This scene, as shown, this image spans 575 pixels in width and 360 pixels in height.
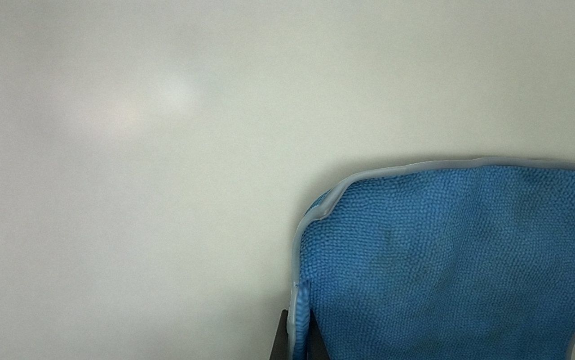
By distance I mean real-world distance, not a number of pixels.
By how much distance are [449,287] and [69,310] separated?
0.639ft

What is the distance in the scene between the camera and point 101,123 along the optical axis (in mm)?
109

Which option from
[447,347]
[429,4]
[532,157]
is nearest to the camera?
[429,4]

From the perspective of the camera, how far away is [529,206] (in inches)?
5.07

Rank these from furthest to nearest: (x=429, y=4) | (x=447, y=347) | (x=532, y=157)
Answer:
(x=447, y=347) → (x=532, y=157) → (x=429, y=4)

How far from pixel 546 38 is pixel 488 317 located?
5.49 inches

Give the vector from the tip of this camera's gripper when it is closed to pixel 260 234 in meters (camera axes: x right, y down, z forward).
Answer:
(-0.018, -0.040, 0.002)

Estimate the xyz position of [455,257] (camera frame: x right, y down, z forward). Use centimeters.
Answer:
(8.2, 3.7, 12.7)

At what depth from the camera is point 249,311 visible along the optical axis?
13.9cm

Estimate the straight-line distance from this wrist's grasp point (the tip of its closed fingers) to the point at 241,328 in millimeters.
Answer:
37

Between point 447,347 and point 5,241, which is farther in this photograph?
point 447,347

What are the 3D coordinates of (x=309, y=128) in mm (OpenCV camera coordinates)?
(10, -22, 115)

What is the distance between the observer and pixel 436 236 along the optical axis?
0.116 metres

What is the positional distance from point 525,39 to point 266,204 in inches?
5.19

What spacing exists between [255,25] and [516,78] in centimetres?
11.5

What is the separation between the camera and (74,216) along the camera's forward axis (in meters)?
0.119

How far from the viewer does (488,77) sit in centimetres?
11.4

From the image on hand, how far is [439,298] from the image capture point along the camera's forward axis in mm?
134

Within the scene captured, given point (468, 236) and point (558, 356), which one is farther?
point (558, 356)

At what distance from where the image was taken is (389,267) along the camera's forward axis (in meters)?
0.119

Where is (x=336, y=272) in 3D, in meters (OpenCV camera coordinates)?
(0.022, 0.043, 0.121)

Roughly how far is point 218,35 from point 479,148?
12.5 cm

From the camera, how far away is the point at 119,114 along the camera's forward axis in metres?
0.108

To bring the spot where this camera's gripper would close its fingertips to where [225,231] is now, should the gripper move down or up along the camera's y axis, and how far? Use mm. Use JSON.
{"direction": "up", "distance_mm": 41}

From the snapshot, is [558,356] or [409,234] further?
[558,356]

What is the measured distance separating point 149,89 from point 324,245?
3.83 inches

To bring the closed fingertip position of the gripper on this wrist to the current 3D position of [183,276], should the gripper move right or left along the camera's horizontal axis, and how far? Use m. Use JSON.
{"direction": "left", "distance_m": 0.057}
